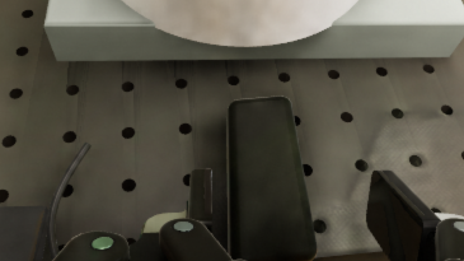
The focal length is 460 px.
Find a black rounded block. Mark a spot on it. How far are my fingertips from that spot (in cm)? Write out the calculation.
Where the fingertips would meet: pixel (288, 188), depth ≈ 16.4 cm
Black rounded block: pixel (272, 223), depth ≈ 16.8 cm
Ahead = object depth - fingertip depth = 16.8 - 16.4 = 0.4 cm
Right of the fingertips ≈ -0.5 cm
Down from the fingertips ≈ 1.3 cm
Straight-line distance = √(ahead² + right² + down²) = √(0.4² + (-0.5)² + 1.3²) = 1.4 cm
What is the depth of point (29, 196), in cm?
18.4
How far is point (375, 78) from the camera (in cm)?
22.8
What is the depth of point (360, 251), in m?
0.181
